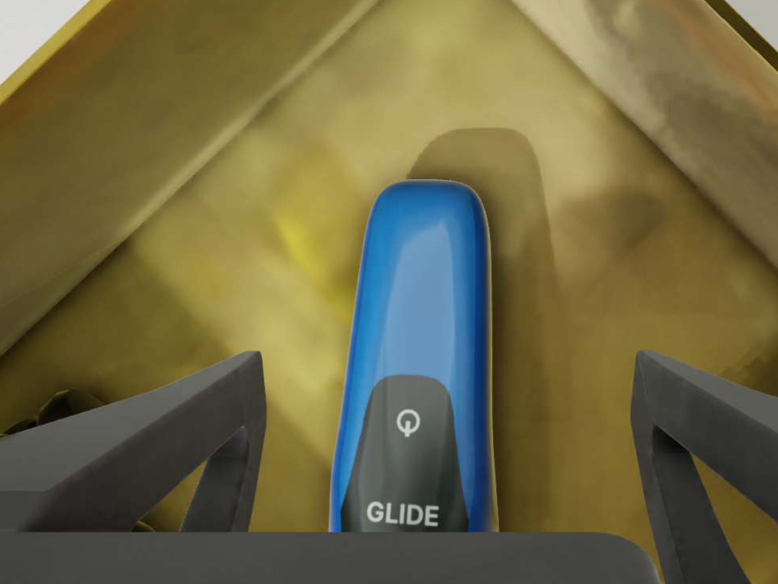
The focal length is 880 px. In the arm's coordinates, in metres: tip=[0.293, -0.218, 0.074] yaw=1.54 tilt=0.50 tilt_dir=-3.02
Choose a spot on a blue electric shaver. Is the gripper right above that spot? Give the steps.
Blue electric shaver: pixel (442, 355)
Where the gripper would land: (473, 353)
Gap right in the picture ≈ -0.009 m
Gap up in the picture ≈ 0.000 m
Picture right, in the arm's axes = (cos(yaw), sin(yaw)) = (cos(1.54), sin(1.54)) = (0.031, 1.000)
Picture up, in the arm's axes = (-sin(yaw), cos(yaw)) = (-1.000, 0.031)
Move = gap right · picture right + gap up · picture up = -0.009 · (0.031, 1.000) + 0.000 · (-1.000, 0.031) = (0.000, -0.009) m
Target = tip + move = (0.293, -0.218) + (0.000, -0.009) = (0.293, -0.227) m
Distance to move = √(0.000² + (-0.009)²) = 0.009 m
Lined up (within 0.02 m)? 0.009 < 0.02, so yes
